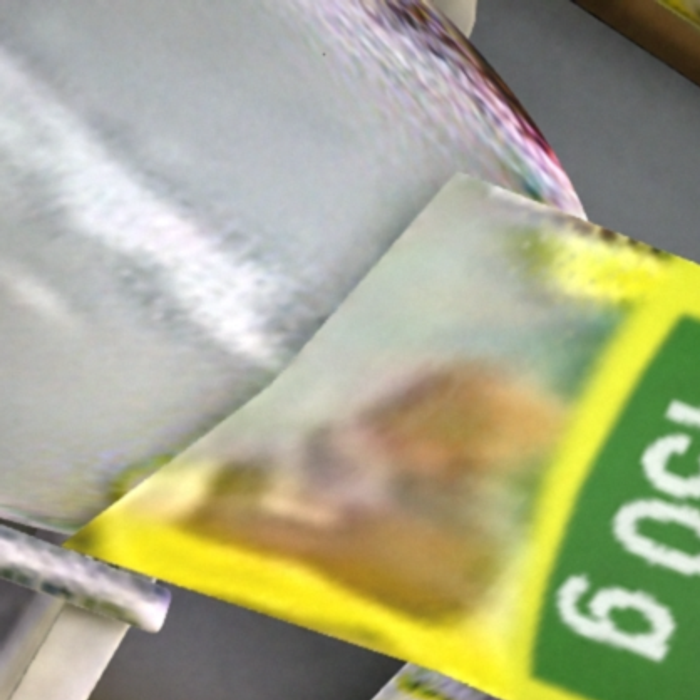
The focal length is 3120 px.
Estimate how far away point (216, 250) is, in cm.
66.3
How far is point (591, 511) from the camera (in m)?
0.661
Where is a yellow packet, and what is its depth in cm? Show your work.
Location: (401, 483)
Endpoints: (454, 679), (625, 236)
Size in pixels = √((625 − 454)² + (679 − 236)²) = 475 px
Actual size ≈ 10.2 cm
Distance = focal length × actual size / size in pixels = 3120 × 10.2 / 475 = 67.0 cm
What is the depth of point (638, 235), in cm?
77.5
